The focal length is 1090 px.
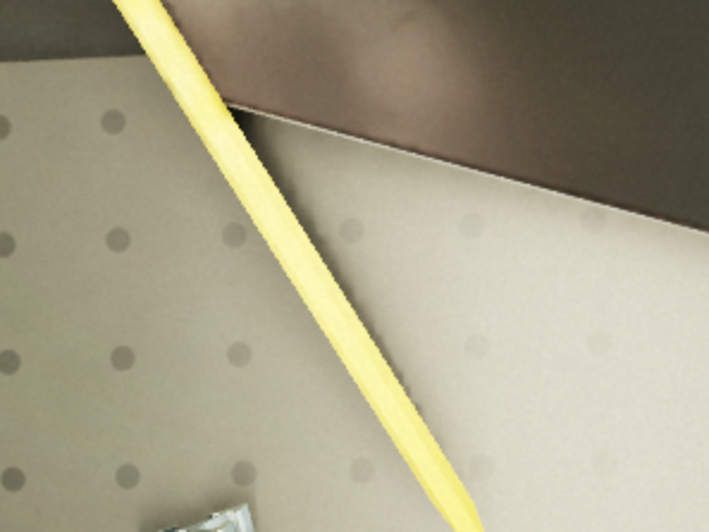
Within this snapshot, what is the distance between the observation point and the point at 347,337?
221mm

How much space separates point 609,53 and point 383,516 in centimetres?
10.7

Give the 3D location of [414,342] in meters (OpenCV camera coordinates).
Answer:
(0.013, 0.016, 0.231)

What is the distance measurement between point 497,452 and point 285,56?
92 mm

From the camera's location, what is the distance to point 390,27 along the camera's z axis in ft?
0.689

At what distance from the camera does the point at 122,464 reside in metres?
0.243

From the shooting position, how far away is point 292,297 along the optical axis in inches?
9.25

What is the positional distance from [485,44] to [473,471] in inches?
3.48

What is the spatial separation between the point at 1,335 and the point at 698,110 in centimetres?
15.4

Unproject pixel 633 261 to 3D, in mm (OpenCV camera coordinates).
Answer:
(58, -1, 222)

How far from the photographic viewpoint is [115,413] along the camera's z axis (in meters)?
0.242

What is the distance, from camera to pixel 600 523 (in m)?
0.225

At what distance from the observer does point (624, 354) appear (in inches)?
8.79

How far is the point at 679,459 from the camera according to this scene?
0.222 m

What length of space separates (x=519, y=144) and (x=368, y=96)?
30mm

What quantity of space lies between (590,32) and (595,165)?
25 millimetres

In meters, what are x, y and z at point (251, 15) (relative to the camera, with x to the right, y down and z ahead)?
(-0.020, -0.049, 0.215)

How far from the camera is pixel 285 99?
21.4cm
